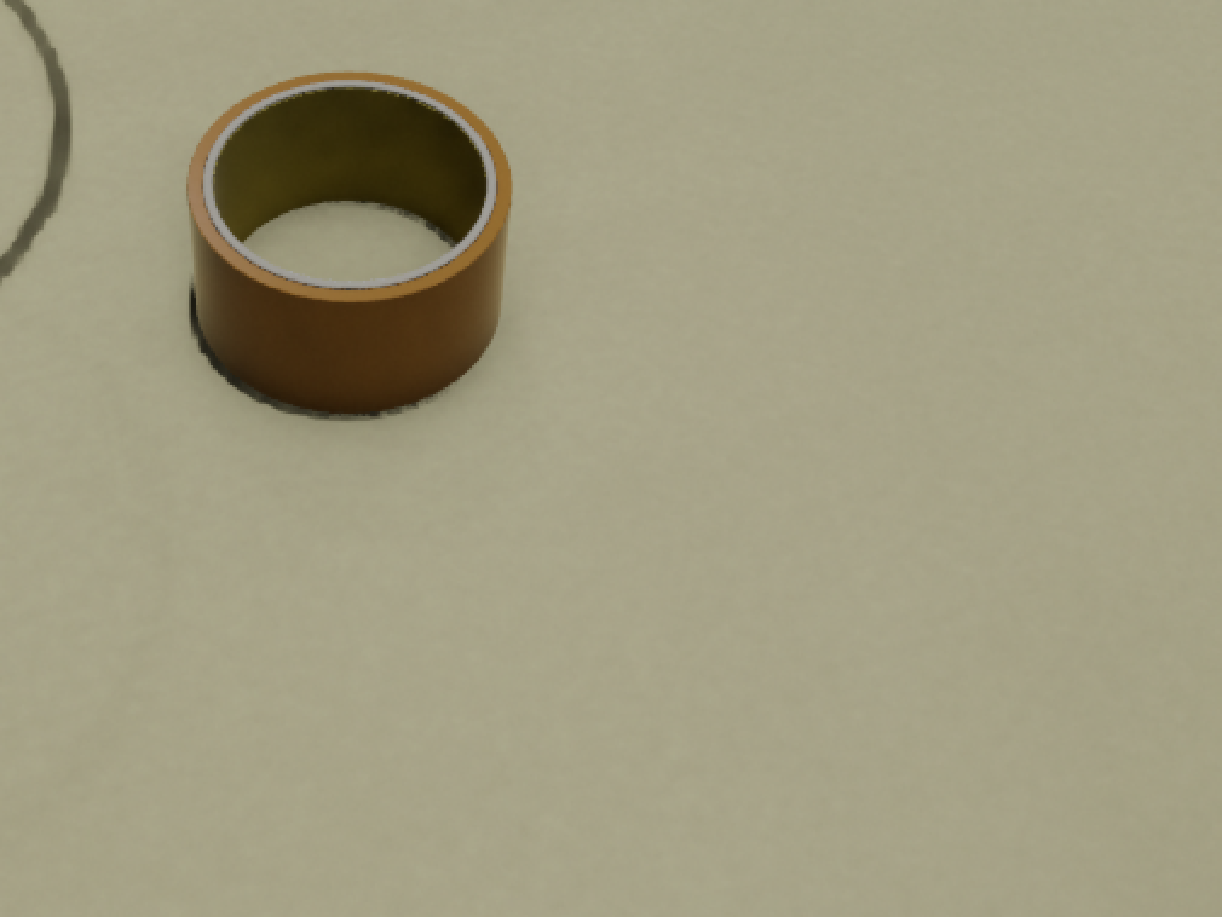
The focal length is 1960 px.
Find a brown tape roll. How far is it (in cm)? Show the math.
Pixel: (315, 146)
Opposite edges: (349, 73), (349, 413)
Apparent size = 413 − 73 = 340 px
True size ≈ 10.1 cm
Distance from the camera = focal length × true size ÷ apparent size = 1960 × 10.1 ÷ 340 = 58.2 cm
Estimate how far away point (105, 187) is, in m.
0.608
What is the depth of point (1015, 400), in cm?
56.4
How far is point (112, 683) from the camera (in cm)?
48.9
